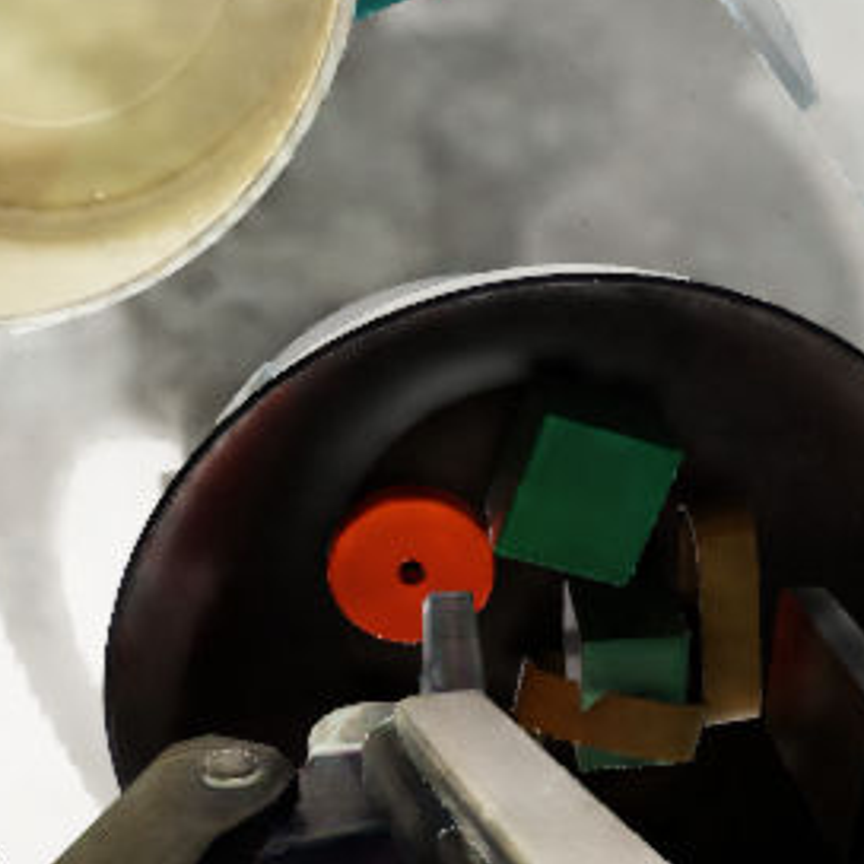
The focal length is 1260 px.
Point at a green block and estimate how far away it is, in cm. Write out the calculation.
Location: (551, 503)
Edges: (550, 567), (615, 394)
Apparent size = sqrt((615 - 550)**2 + (567 - 394)**2) = 185 px
Actual size ~ 3.8 cm
Distance = focal length * actual size / apparent size = 1260 * 3.8 / 185 = 25.9 cm
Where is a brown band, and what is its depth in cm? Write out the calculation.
Location: (681, 725)
Edges: (518, 682), (698, 736)
Apparent size = sqrt((698 - 518)**2 + (736 - 682)**2) = 188 px
Actual size ~ 4.1 cm
Distance = focal length * actual size / apparent size = 1260 * 4.1 / 188 = 27.5 cm
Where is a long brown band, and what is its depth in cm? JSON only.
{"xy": [729, 649], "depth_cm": 26.8}
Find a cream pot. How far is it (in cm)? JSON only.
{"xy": [14, 65], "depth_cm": 23.3}
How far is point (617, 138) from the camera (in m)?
0.27
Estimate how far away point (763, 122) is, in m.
0.27
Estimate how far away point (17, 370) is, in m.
0.29
